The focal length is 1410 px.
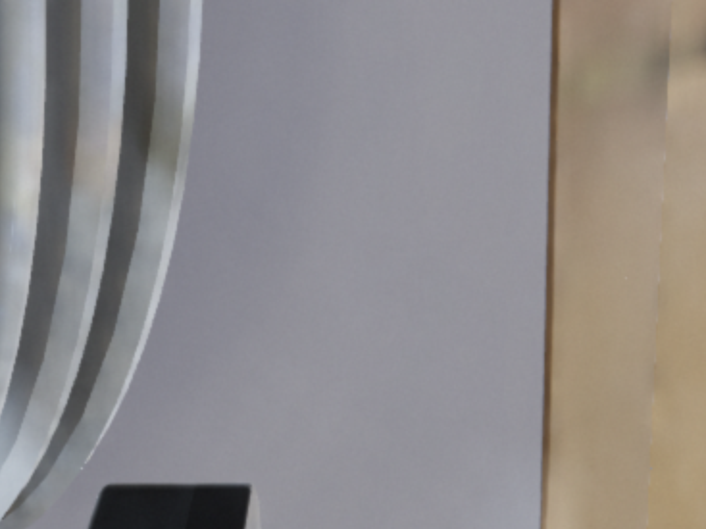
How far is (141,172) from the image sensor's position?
13.0 centimetres

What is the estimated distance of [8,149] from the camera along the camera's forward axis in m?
0.116

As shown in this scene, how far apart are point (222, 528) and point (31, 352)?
0.246 ft

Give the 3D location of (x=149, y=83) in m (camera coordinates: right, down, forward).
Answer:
(-0.018, -0.016, 0.125)

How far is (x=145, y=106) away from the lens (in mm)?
127

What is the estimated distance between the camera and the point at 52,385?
0.453ft

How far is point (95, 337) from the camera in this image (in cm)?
14.5

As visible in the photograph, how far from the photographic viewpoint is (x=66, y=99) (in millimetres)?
122

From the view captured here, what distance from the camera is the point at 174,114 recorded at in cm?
12.5

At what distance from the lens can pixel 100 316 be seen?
0.470 feet

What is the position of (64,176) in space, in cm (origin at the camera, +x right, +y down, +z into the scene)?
(-2.5, -0.8, 12.5)

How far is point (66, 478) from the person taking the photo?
0.159 m

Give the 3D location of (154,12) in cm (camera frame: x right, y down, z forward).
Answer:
(-1.7, -2.2, 12.2)
